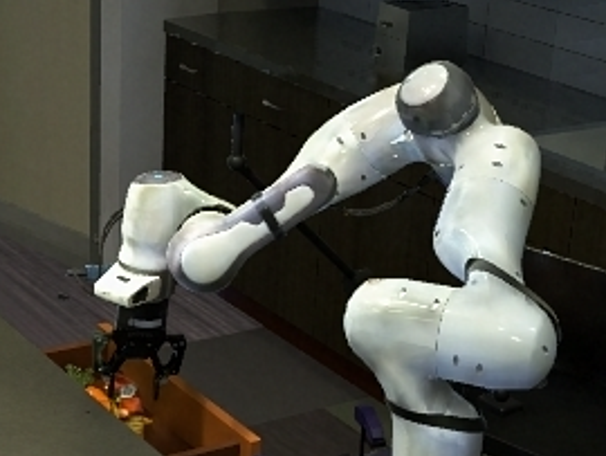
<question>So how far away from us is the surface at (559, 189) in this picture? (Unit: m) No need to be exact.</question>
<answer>~3.4 metres</answer>
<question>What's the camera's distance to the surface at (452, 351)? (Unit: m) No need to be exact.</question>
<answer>~1.7 metres</answer>
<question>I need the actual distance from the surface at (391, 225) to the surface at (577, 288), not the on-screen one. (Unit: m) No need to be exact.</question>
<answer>~1.6 metres</answer>
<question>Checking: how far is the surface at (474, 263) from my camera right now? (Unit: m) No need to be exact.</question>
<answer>~1.7 metres</answer>
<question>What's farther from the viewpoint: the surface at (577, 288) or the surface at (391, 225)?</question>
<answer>The surface at (391, 225)</answer>
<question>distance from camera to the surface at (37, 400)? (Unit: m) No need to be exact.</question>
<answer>~2.1 metres</answer>
